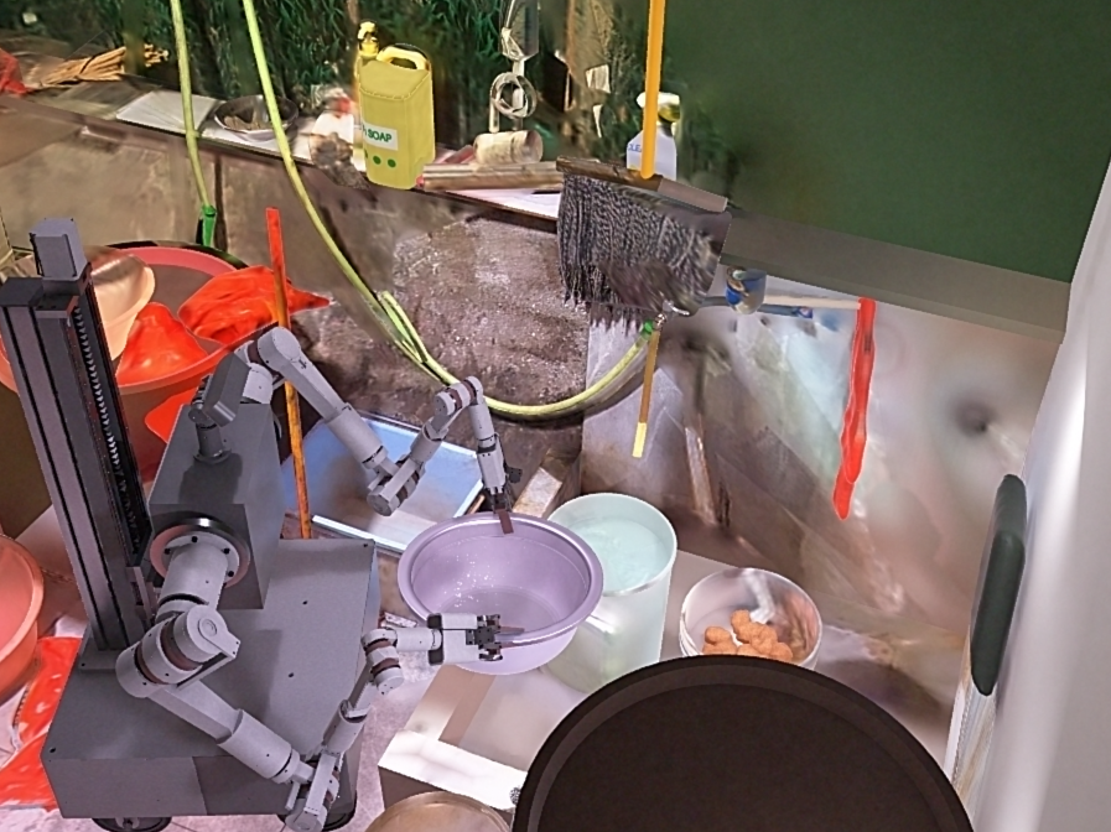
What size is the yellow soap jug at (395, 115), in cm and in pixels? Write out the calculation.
Physical span: about 31.4 cm
Opposite edges: (393, 44), (399, 187)
Span in pixels = sqrt((399 - 393)^2 + (187 - 44)^2) = 143 px
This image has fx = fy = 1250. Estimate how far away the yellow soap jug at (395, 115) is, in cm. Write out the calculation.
Distance = focal length * physical span / span in pixels = 1250 * 31.4 / 143 = 274.5 cm
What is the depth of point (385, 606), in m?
3.109
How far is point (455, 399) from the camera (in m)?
2.441
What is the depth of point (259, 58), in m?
2.774
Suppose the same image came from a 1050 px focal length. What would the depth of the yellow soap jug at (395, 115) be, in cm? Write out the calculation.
Distance = focal length * physical span / span in pixels = 1050 * 31.4 / 143 = 230.6 cm
